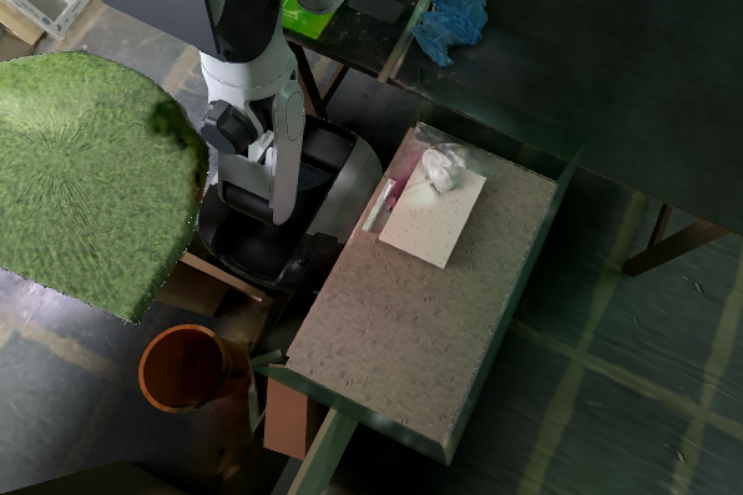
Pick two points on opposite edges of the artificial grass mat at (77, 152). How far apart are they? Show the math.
Physical size ≈ 69.6 cm
Endpoints: (25, 279), (115, 61)
Size in the image = √((115 − 25)² + (279 − 61)²) = 236 px
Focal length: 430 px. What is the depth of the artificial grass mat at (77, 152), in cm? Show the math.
Distance = focal length × physical size ÷ size in the image = 430 × 69.6 ÷ 236 = 126.8 cm
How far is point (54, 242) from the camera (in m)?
1.20
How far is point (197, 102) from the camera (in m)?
2.16
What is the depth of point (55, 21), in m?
2.19
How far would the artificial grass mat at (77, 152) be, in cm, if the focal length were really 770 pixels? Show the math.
Distance = focal length × physical size ÷ size in the image = 770 × 69.6 ÷ 236 = 227.1 cm
